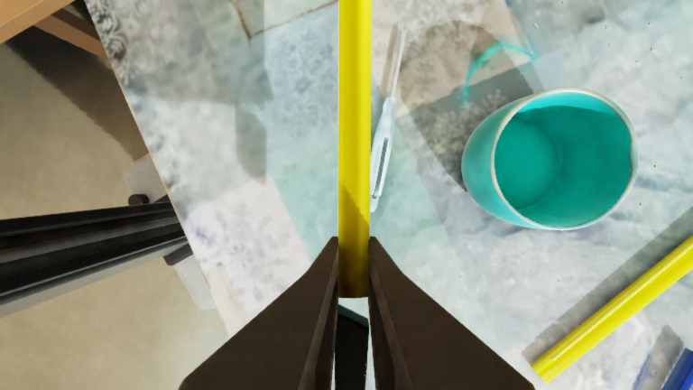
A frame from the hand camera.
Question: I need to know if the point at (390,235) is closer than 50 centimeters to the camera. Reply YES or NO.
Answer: YES.

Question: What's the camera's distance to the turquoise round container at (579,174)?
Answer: 17.5 centimeters.

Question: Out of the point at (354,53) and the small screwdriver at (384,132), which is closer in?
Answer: The point at (354,53).

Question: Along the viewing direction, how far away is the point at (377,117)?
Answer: 19.6 centimeters.

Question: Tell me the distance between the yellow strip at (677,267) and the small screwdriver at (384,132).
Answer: 21.0 centimeters.

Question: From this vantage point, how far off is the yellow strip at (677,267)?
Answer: 18.1 centimeters.

